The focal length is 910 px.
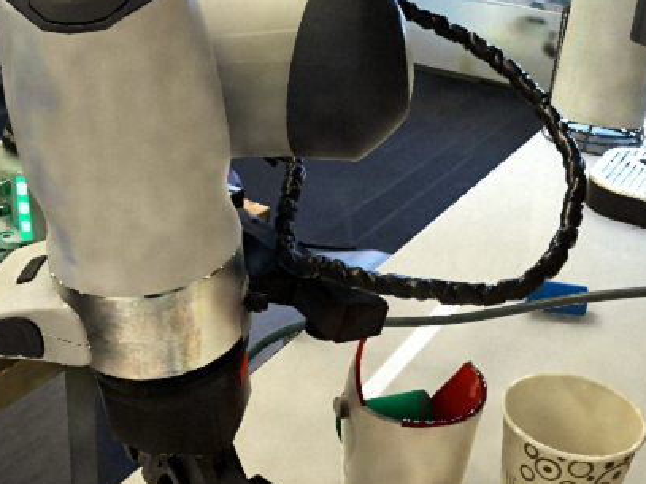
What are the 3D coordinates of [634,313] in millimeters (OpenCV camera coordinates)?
(317, 73, 898)

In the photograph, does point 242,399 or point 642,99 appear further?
point 642,99

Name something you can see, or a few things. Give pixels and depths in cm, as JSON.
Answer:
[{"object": "patterned paper cup", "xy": [554, 443], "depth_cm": 58.7}]

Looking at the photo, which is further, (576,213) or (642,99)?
(642,99)

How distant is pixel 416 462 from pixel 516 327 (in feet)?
1.133

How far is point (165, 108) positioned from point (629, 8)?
1076mm

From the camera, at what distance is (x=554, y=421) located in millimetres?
582

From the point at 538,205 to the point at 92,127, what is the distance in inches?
34.43

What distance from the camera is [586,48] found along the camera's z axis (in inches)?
51.67

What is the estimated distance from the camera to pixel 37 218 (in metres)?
1.086

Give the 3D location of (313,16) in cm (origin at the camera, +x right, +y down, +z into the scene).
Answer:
(-0.4, -10.5, 42.6)

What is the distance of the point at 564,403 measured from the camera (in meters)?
0.577

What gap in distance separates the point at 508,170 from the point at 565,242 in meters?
0.843

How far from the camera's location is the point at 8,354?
436mm

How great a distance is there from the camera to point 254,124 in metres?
0.443

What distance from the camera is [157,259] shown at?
1.286 ft

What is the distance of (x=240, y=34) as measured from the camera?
1.404 ft

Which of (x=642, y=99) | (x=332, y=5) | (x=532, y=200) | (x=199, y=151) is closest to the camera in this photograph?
(x=199, y=151)
